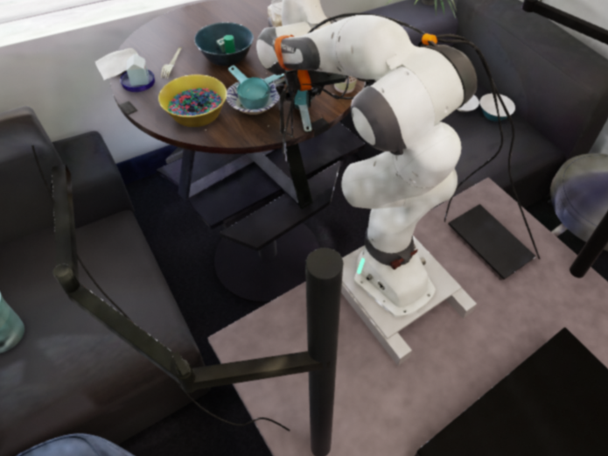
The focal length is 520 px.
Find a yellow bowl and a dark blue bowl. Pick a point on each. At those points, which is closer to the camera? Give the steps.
Yellow bowl: pixel (179, 85), depth ≈ 144.2 cm
Dark blue bowl: pixel (241, 41), depth ≈ 165.5 cm
Depths: 144.2 < 165.5
Closer: yellow bowl
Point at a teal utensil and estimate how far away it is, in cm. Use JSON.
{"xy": [250, 90], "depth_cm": 148.1}
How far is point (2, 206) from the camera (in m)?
1.821
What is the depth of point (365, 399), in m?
1.205
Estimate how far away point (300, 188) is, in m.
1.757
